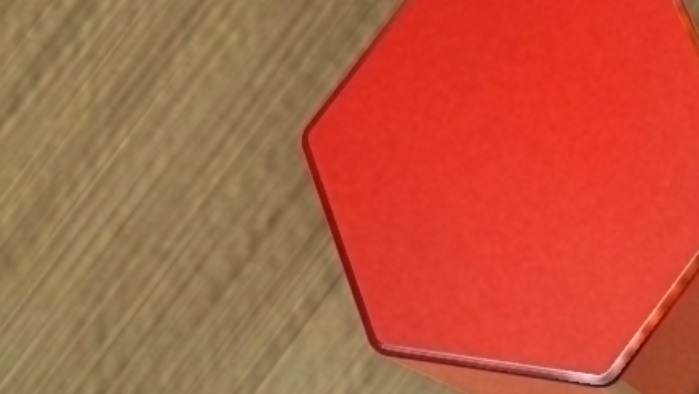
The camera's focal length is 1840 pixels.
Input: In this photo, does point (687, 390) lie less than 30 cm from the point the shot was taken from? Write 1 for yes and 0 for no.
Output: 1
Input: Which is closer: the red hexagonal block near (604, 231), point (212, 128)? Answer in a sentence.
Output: That's the red hexagonal block near (604, 231).
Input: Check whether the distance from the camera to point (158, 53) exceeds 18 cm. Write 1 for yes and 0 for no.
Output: 1
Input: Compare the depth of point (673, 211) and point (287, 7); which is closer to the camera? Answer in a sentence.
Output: Point (673, 211) is nearer.
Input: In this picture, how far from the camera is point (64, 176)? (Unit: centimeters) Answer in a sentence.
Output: That's 23.2 cm.
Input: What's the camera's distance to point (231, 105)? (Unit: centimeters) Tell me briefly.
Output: Maybe 22.7 cm.
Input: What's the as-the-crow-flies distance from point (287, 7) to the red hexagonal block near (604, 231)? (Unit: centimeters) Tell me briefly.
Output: Roughly 7.3 cm.
